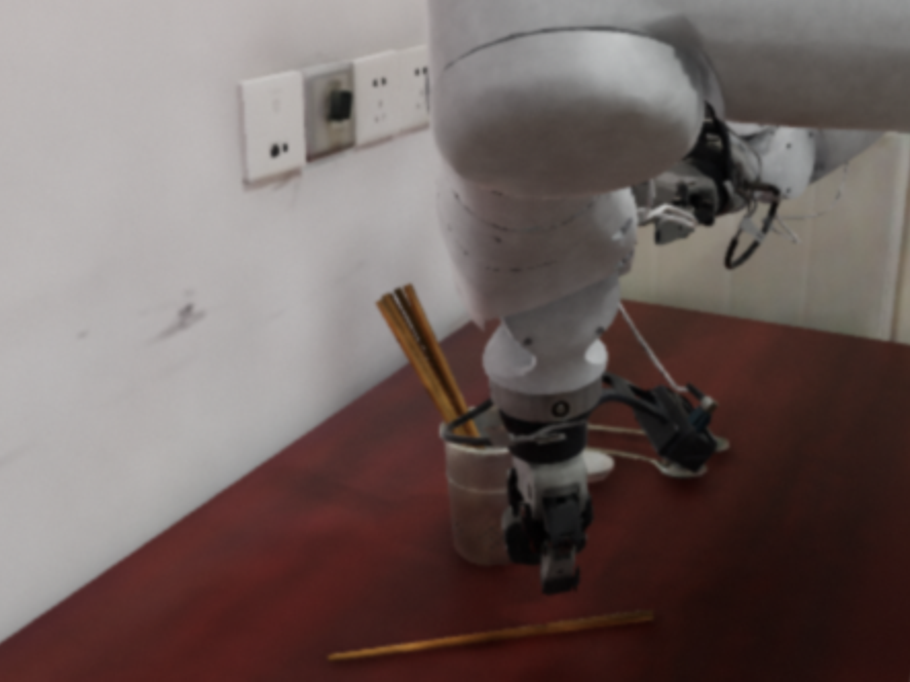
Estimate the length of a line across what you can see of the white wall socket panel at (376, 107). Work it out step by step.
Real span: about 8.8 cm
Opposite edges: (374, 53), (378, 139)
Apparent span = sqrt((378 - 374)^2 + (139 - 53)^2) = 86 px
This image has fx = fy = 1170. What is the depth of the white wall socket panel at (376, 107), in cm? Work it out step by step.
Depth = focal length * real span / apparent span = 1170 * 8.8 / 86 = 119.7 cm
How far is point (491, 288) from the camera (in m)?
0.614
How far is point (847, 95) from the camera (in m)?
0.424
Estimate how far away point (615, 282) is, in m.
0.708
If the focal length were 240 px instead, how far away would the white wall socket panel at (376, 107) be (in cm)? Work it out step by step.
Depth = focal length * real span / apparent span = 240 * 8.8 / 86 = 24.6 cm
